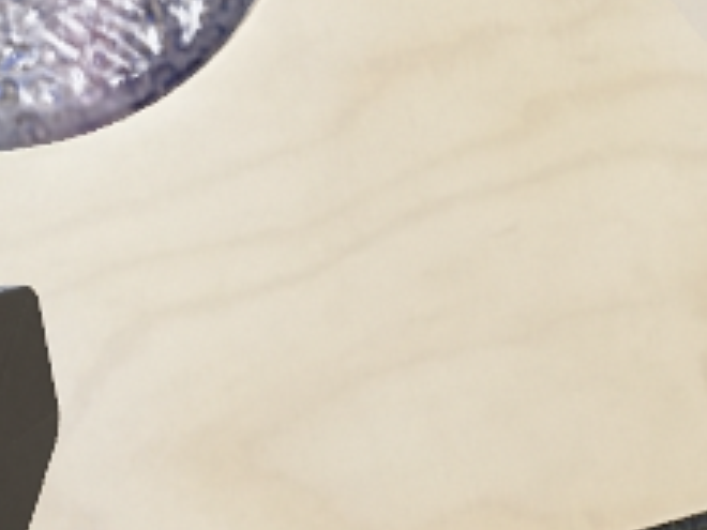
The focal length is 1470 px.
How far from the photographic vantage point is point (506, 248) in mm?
450

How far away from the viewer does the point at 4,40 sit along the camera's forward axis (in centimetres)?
42.7

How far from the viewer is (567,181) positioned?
0.458 m

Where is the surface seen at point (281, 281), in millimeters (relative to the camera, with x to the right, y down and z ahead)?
(-20, 5, 428)

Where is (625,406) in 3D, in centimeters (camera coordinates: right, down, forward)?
(8.5, 4.5, 45.7)

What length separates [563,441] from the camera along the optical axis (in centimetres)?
45.0

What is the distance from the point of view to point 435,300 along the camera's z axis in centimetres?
44.1

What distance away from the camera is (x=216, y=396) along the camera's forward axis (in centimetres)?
42.0

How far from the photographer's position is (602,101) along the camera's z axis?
464 mm

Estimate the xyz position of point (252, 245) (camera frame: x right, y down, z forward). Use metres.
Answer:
(-0.028, -0.006, 0.427)

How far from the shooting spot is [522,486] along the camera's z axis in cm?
44.4

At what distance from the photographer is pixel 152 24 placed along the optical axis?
439mm

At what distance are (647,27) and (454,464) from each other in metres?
0.155
